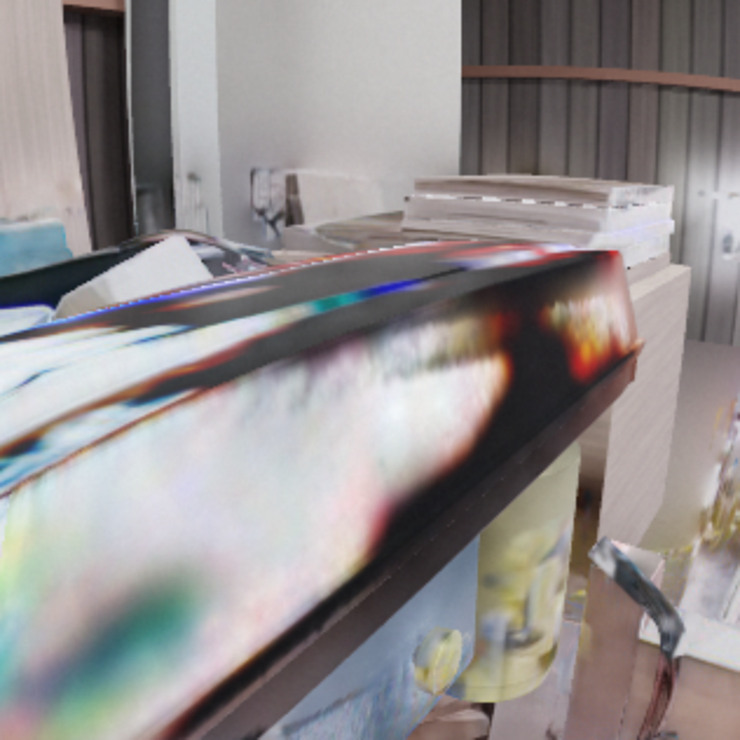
Taking depth into account, point <537, 532> and point <670, 361> are 97.0 cm apart.
Point <254, 432> and point <638, 497> differ in depth, and the closer of them is point <254, 432>.
Measured from the camera, point <670, 361> is 127.4 cm away.
From the lens, point <324, 366> is about 20.2 cm away.
Between point <638, 497> and point <572, 333>, the distance is 95.0 cm.
Of point <59, 64> and point <537, 532>, the one farther from the camera is point <59, 64>.
From the viewpoint of this photo, point <572, 333> is 37.1 cm away.
The actual distance between point <254, 432> and point <59, 64> is close to 130.6 cm.
